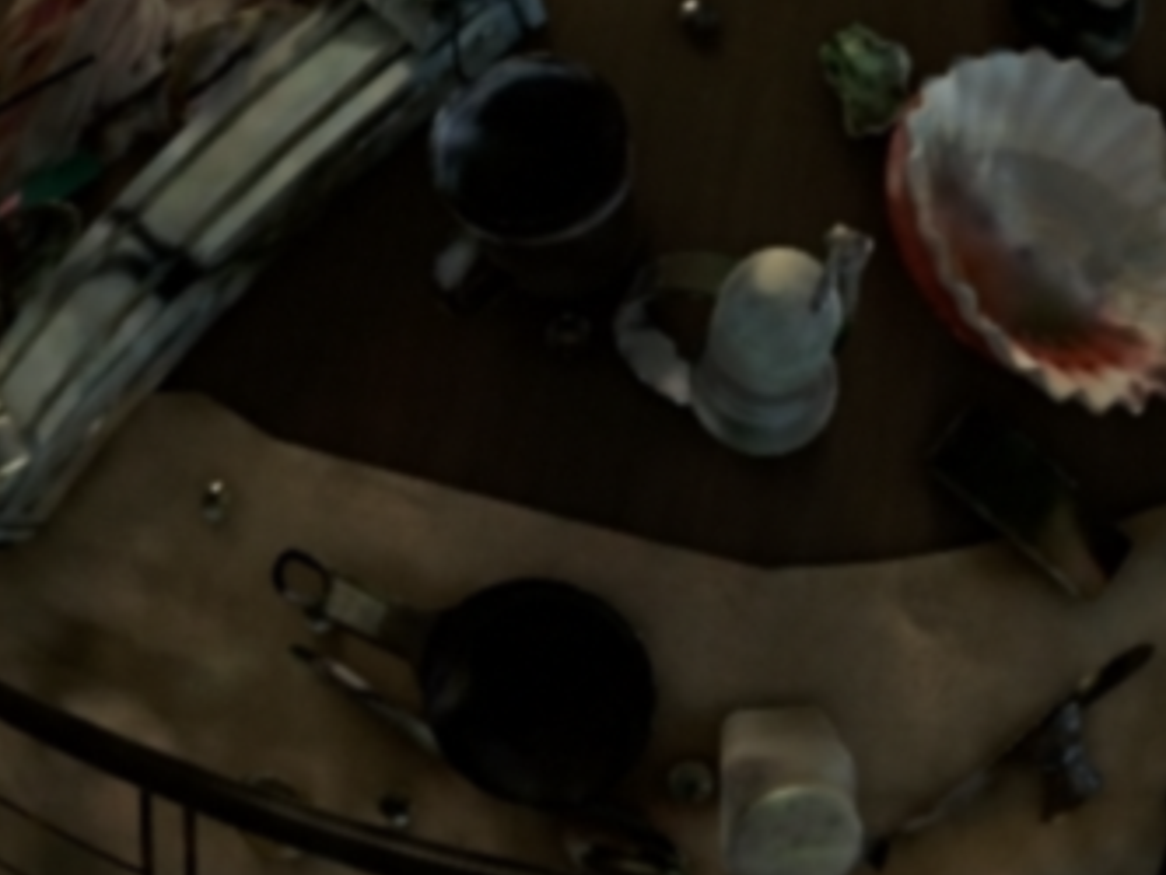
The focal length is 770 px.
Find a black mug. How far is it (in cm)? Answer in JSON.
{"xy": [533, 204], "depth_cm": 33.0}
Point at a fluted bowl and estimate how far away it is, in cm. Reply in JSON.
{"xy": [1041, 236], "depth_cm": 28.8}
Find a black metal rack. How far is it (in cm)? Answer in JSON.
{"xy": [404, 862], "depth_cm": 17.3}
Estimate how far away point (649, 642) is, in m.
0.31
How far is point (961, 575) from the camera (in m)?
0.29
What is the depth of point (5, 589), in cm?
35.9
